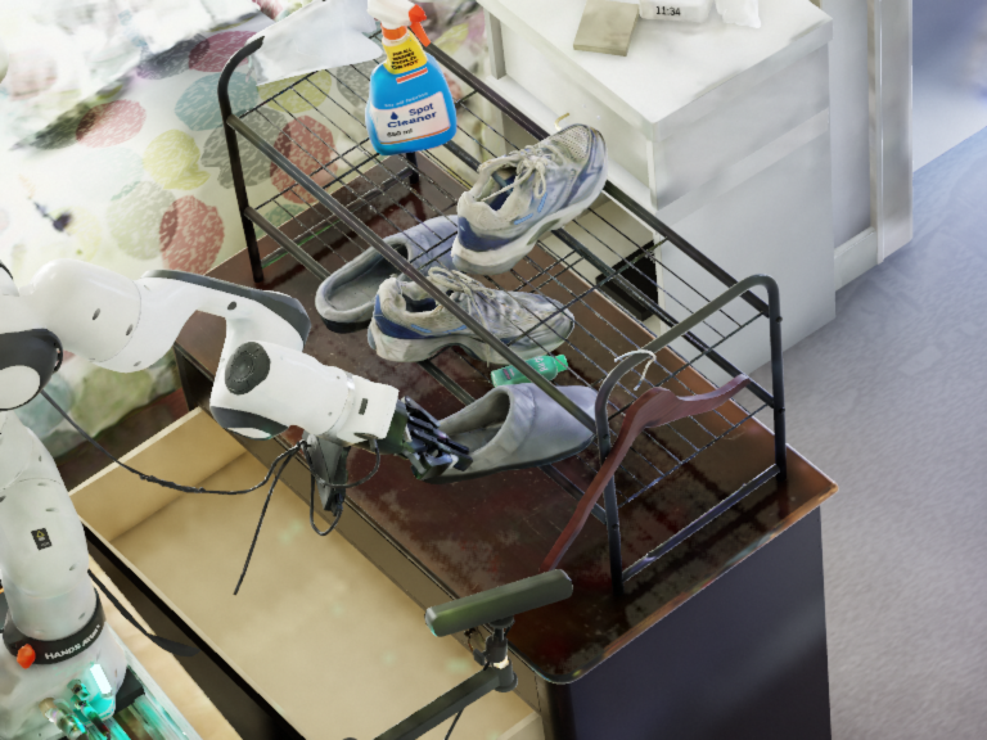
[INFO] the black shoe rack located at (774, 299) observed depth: 4.41 m
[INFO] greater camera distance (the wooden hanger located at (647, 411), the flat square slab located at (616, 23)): the flat square slab
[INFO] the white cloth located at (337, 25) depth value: 4.81 m
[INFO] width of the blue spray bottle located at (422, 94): 0.11 m
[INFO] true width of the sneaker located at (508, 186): 0.12 m
